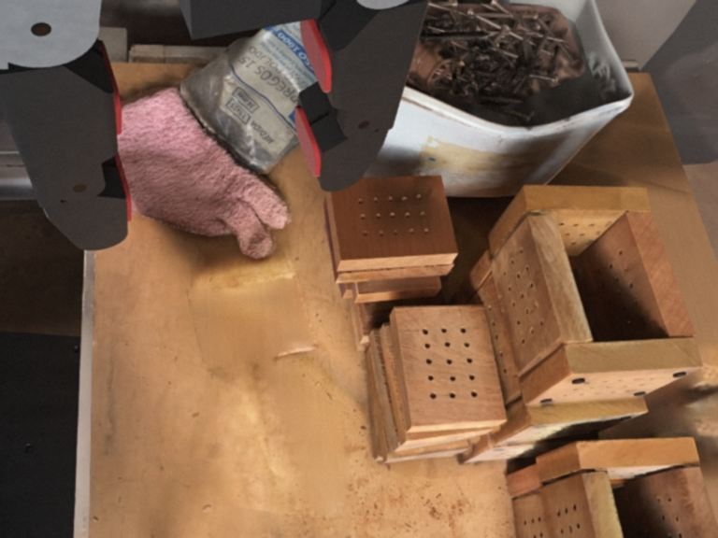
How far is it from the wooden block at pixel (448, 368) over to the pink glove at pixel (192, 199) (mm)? Roughly 275 millimeters
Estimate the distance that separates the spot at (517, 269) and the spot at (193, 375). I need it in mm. Roughly 276 millimeters
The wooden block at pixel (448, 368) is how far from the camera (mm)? Roughly 503 millimeters
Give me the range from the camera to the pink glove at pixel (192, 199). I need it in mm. Roughly 627 millimeters
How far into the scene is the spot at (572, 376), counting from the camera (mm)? Roughly 419 millimeters
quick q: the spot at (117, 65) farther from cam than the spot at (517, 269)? Yes
